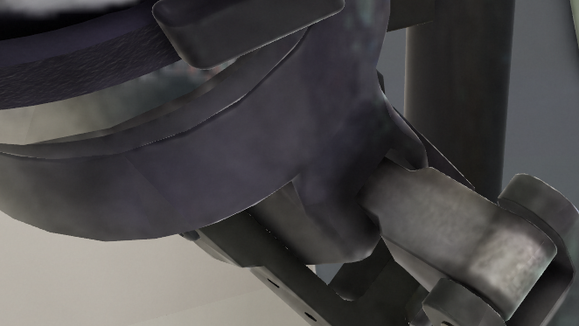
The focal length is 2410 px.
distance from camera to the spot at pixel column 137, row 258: 72.9 in
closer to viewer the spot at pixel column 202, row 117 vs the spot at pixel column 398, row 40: the spot at pixel column 202, row 117
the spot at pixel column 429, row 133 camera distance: 28.8 in
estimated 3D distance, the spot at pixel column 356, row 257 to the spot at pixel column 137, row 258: 58.8 in
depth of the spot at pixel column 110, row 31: 10.7 in
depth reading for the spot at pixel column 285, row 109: 12.9 in
